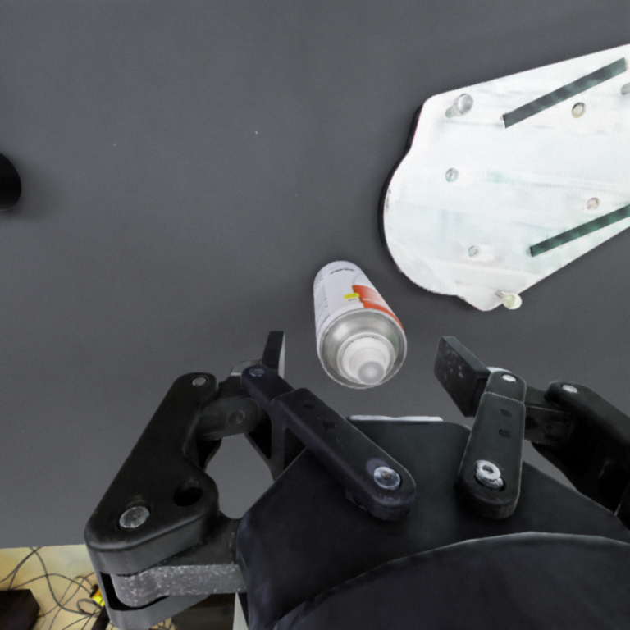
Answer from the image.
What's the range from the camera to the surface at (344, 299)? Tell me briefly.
Roughly 19.1 cm.
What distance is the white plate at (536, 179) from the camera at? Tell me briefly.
26.4 cm.
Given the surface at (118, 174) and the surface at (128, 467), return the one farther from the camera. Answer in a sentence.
The surface at (118, 174), it's more distant.
